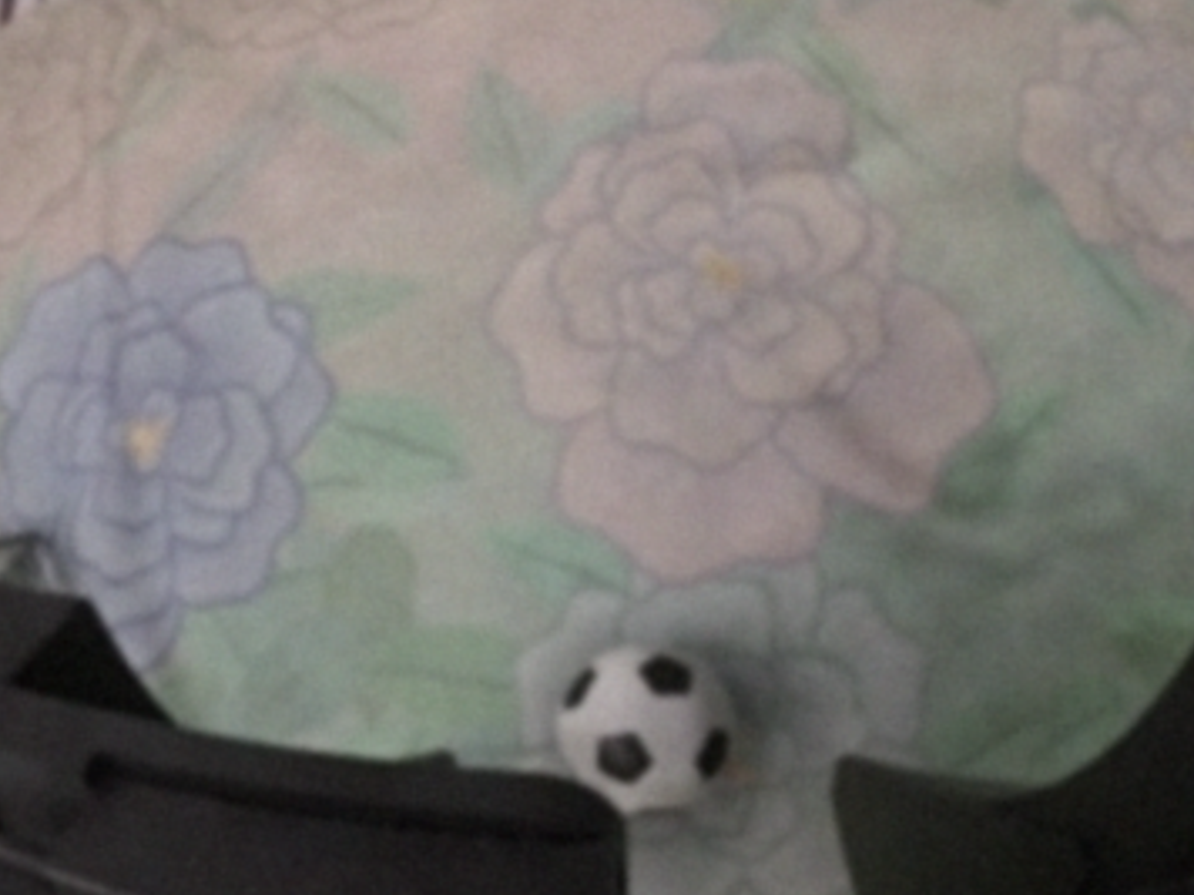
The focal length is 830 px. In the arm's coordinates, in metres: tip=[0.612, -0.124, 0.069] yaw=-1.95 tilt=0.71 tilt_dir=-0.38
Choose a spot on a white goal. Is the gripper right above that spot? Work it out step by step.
White goal: at (21, 541)
Going straight down, the gripper lands at: (645, 762)
Gap right in the image: about -0.167 m
Gap up in the image: about 0.037 m
Image right, in the arm's axes = (cos(yaw), sin(yaw)) = (cos(-1.95), sin(-1.95)) = (-0.370, -0.929)
Image up, in the arm's axes = (-sin(yaw), cos(yaw)) = (0.929, -0.370)
Move = gap right * image right + gap up * image up = -0.167 * (-0.370, -0.929) + 0.037 * (0.929, -0.370) = (0.096, 0.141) m
New position = tip + move = (0.612, -0.124) + (0.096, 0.141) = (0.708, 0.017) m
Distance to move = sqrt(0.096^2 + 0.141^2) = 0.171 m
Lined up (within 0.02 m)? 0.171 >= 0.02, so no
